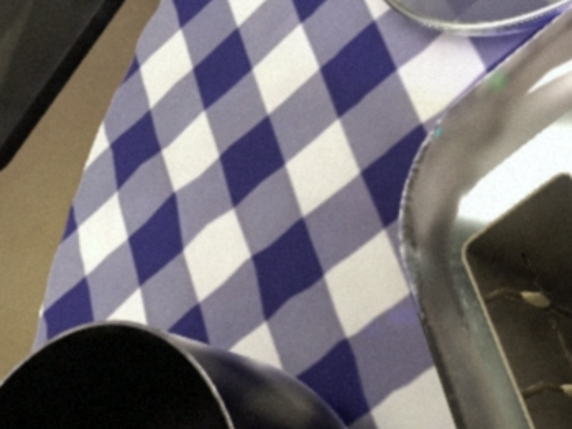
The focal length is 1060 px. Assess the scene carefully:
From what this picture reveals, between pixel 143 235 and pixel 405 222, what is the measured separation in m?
0.422

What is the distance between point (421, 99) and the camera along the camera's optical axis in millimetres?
538

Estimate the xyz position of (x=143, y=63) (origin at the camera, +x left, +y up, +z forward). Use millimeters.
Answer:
(97, 104, 739)

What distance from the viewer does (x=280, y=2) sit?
2.133 feet

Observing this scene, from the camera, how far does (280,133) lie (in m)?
0.610

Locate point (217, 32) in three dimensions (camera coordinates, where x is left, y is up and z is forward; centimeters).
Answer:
(4.4, 11.8, 68.8)

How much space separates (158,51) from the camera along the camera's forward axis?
73.0 cm

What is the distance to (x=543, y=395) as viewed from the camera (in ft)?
0.781

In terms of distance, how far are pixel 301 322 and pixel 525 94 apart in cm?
31.6

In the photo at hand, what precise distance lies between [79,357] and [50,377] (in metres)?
0.021

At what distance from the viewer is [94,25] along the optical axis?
0.806 m

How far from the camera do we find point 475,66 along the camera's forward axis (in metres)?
0.518

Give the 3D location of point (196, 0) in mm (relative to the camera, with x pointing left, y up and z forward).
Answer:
(60, 144, 717)

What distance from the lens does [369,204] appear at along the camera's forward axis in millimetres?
542

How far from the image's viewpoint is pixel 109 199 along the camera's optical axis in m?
0.715
